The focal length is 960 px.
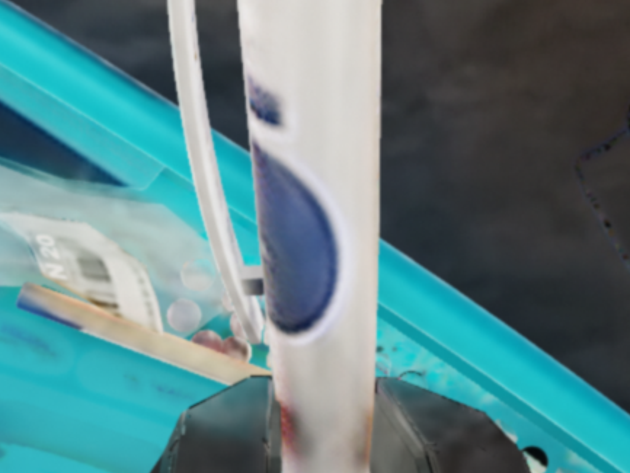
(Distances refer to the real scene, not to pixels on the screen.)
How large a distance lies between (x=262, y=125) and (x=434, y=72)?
0.117m

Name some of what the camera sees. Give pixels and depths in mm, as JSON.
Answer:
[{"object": "small clear bag", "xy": [13, 216], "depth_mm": 164}, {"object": "wooden stick", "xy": [114, 326], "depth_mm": 185}]

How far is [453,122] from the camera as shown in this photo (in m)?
0.191

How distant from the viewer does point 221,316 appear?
0.196m

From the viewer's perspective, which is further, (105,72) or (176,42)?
(105,72)

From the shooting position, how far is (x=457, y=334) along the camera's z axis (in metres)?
0.126

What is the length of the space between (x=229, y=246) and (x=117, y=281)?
0.323 feet

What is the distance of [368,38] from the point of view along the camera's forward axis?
0.238 ft

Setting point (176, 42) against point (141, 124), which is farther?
point (141, 124)

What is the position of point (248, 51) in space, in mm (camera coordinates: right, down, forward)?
(-5, -14, 74)

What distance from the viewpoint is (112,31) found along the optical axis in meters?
0.181

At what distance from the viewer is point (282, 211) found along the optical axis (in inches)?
3.14

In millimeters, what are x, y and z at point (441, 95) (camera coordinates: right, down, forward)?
(25, -28, 189)

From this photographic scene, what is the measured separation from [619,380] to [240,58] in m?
0.108

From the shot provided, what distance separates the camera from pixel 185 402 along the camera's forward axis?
0.661 ft

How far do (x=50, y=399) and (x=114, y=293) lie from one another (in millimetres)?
34

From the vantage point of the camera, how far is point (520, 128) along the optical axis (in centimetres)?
19.2
